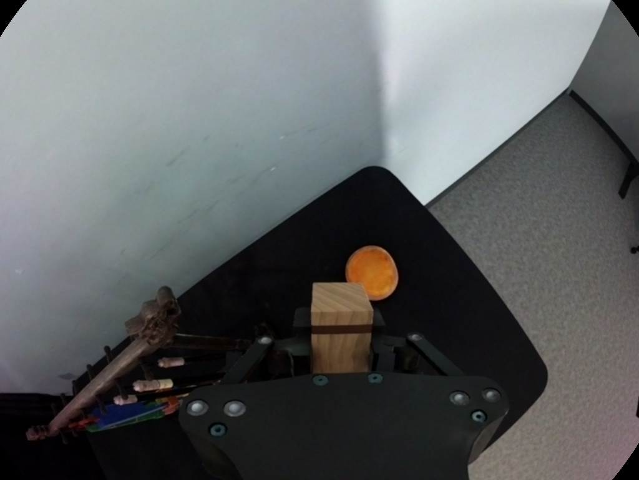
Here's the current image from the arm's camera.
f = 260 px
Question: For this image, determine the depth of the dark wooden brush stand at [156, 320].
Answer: Roughly 13.8 centimeters from the viewpoint.

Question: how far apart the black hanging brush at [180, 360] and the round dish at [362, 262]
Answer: Best guess: 36.9 centimeters.

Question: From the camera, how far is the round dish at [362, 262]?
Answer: About 49.0 centimeters.

